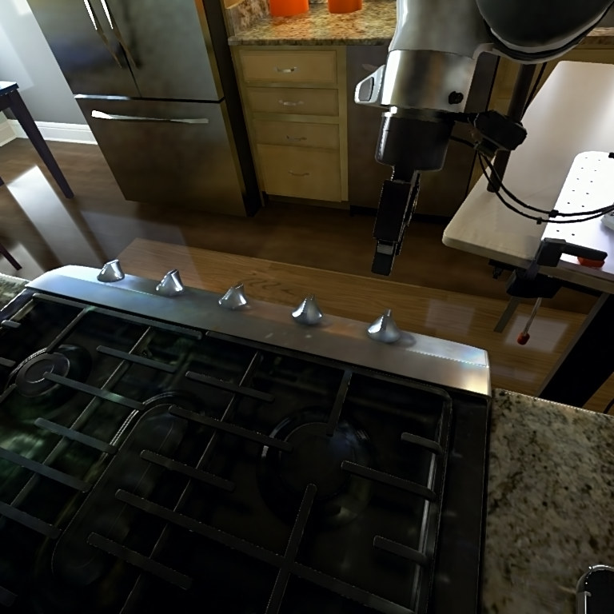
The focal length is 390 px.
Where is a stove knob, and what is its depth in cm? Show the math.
Pixel: (388, 326)
Endpoints: (368, 334), (394, 322)
Apparent span = sqrt((394 - 368)^2 + (334 - 322)^2) = 29 px
Actual span ≈ 4.1 cm
Depth = focal length * actual span / apparent span = 390 * 4.1 / 29 = 55.1 cm
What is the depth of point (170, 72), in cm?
180.2
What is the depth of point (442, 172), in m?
1.860
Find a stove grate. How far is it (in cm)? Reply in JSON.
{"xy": [346, 589], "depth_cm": 34.0}
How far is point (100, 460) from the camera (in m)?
0.484
